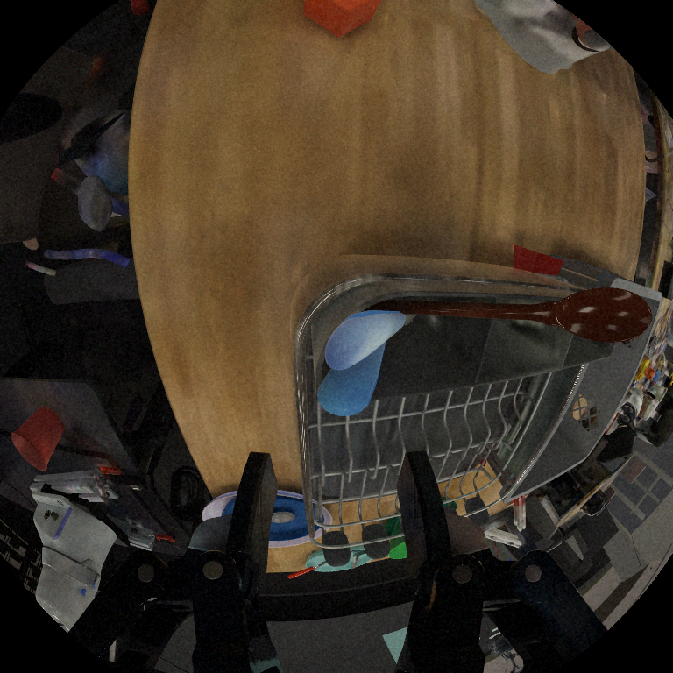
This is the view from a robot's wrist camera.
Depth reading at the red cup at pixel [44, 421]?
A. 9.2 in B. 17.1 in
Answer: A. 9.2 in
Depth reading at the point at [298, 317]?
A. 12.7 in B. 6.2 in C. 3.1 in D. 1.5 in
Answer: B. 6.2 in
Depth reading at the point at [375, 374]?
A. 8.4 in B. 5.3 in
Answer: B. 5.3 in
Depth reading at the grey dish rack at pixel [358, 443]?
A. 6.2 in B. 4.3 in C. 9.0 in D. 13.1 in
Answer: D. 13.1 in
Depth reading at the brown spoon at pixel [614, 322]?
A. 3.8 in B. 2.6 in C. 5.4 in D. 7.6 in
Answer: A. 3.8 in
